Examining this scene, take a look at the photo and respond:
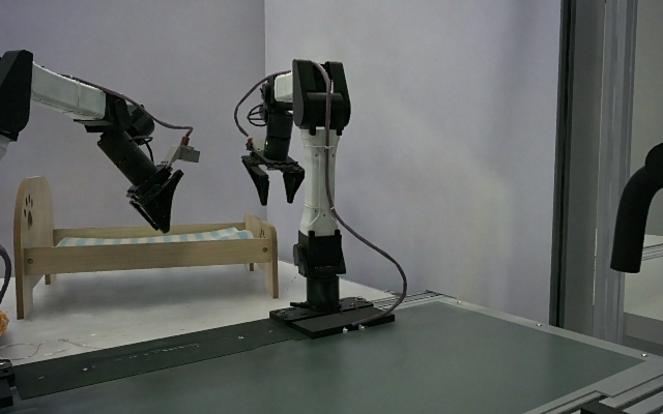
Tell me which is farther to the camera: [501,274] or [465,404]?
[501,274]

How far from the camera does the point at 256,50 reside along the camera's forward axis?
1802 millimetres

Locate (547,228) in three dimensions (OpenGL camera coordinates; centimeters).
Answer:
(39.1, -3.8, -102.1)

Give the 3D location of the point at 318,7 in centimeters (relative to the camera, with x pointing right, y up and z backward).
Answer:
(-3.6, 55.4, -156.5)

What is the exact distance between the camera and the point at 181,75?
1672 mm

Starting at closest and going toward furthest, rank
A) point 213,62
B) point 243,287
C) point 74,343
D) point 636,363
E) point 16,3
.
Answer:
point 636,363 → point 74,343 → point 243,287 → point 16,3 → point 213,62

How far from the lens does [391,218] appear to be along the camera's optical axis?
136.6 centimetres

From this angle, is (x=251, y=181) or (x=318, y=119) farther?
(x=251, y=181)

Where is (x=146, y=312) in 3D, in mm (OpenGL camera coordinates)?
(-364, -207, -1108)

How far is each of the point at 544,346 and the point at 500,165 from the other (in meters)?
0.363

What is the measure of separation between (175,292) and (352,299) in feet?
1.375

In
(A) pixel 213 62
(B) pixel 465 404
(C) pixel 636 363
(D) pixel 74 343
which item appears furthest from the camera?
(A) pixel 213 62

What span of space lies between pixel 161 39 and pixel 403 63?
0.752 m

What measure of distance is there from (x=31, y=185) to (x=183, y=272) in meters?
0.450

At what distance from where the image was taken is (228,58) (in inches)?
68.91

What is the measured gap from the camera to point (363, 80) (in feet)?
4.672

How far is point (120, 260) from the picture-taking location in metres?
1.117

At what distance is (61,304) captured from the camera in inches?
45.84

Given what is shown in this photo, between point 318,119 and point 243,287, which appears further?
point 243,287

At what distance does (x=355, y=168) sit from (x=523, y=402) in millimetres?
862

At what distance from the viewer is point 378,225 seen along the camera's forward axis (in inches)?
55.34

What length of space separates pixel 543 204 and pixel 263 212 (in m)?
1.035

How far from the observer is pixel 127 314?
1094 millimetres
